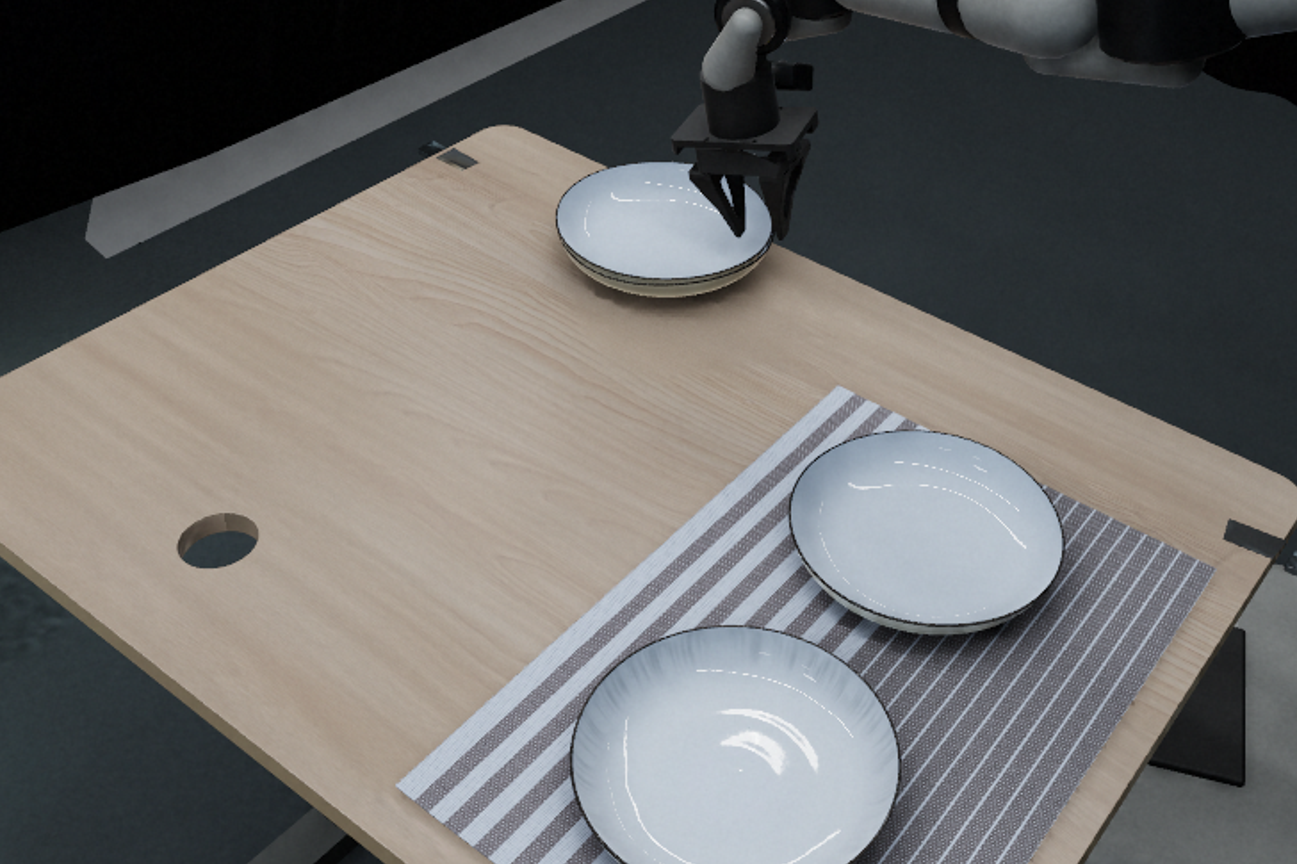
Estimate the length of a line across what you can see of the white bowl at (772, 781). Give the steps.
True span ≈ 18.1 cm
Edge pixels: (570, 766), (901, 766)
Span in pixels = 901 - 570 = 331 px
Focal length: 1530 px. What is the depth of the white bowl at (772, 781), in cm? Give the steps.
Distance = focal length × true span / span in pixels = 1530 × 18.1 / 331 = 83.7 cm
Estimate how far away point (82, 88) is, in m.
2.312
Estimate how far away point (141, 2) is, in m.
2.323
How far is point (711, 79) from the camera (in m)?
1.144
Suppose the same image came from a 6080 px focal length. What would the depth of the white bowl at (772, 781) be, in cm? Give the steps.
Distance = focal length × true span / span in pixels = 6080 × 18.1 / 331 = 332.5 cm
